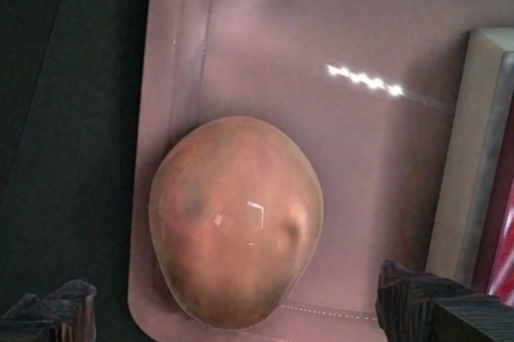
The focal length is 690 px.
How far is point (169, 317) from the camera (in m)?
0.190
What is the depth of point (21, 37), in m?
0.163
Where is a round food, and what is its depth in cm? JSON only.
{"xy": [217, 187], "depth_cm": 13.9}
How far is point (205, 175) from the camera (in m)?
0.141
